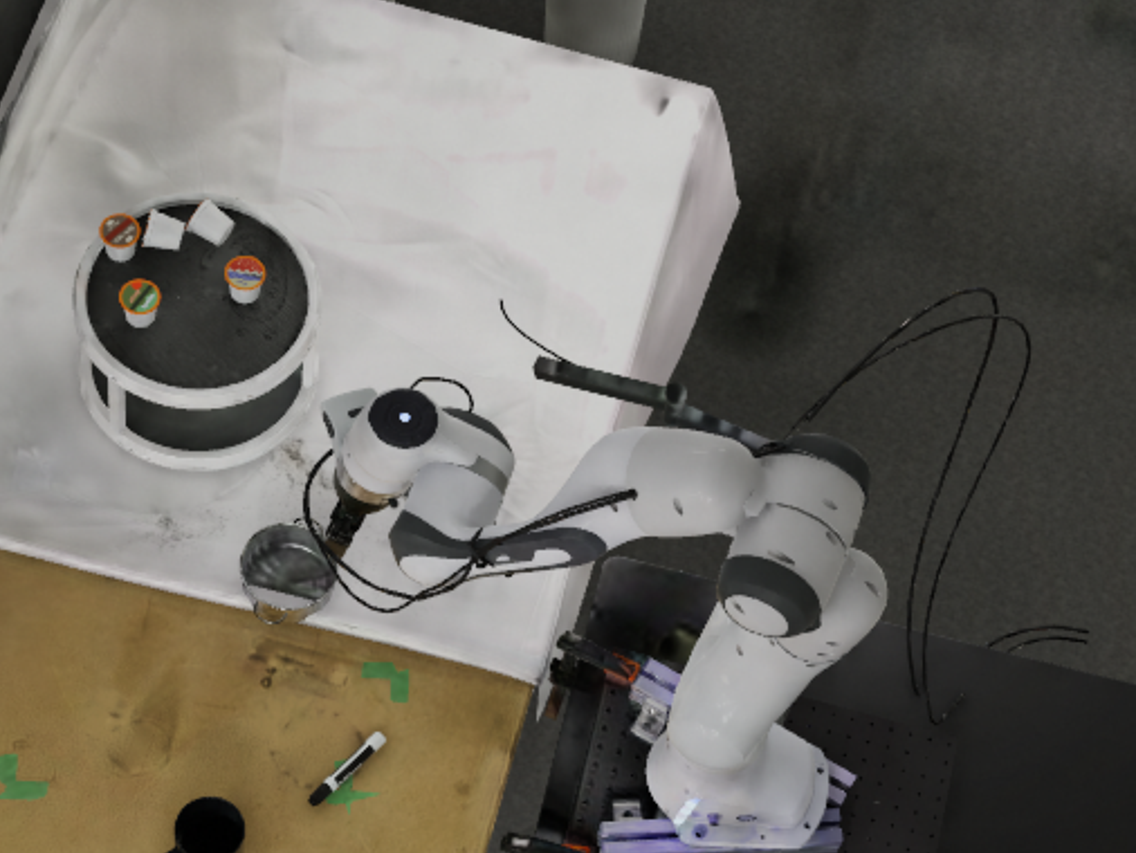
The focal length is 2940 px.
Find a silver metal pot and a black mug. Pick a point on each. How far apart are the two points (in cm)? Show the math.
Silver metal pot: at (281, 553), depth ≈ 370.0 cm
Black mug: at (212, 820), depth ≈ 350.6 cm
Gap in the image plane ≈ 33.0 cm
Depth gap = 370.0 - 350.6 = 19.4 cm
Total distance = sqrt(gap in the image plane^2 + depth gap^2) = sqrt(33.0^2 + 19.4^2) = 38.3 cm
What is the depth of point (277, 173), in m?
3.940
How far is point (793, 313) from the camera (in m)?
4.779
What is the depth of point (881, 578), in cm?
300.6
